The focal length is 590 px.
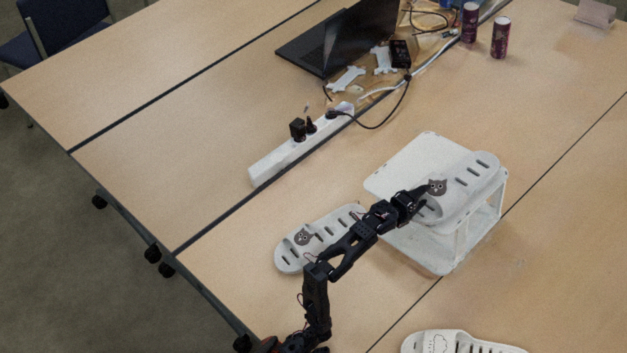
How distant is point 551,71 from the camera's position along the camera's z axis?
185.6cm

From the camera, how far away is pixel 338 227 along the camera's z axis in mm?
1500

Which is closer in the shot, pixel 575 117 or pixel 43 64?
pixel 575 117

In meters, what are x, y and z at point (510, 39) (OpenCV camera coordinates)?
(0.666, -0.462, 1.996)

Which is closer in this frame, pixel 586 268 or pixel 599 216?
pixel 586 268

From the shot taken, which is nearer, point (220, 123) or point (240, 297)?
point (240, 297)

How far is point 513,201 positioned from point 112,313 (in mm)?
1564

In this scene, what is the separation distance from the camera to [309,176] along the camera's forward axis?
1.658 m

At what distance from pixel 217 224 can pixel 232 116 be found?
434 millimetres

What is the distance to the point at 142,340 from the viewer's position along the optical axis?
217.8cm

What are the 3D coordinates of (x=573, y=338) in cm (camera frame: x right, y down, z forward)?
(54.6, 34.0, 124.2)

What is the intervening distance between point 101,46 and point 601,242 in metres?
1.833

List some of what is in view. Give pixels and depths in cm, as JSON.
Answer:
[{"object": "purple can", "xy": [501, 23], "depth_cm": 184.1}, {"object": "pale rectangular slab", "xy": [583, 13], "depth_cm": 200.3}, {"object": "power strip", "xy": [313, 132], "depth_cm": 170.9}, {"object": "flat white cutout", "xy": [379, 53], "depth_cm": 200.5}, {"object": "laptop", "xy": [358, 21], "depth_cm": 186.8}]

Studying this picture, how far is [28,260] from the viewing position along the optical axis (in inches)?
98.72

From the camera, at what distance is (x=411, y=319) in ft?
4.316

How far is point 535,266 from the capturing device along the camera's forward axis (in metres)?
1.373

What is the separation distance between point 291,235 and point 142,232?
3.697 feet

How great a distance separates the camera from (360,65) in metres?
1.979
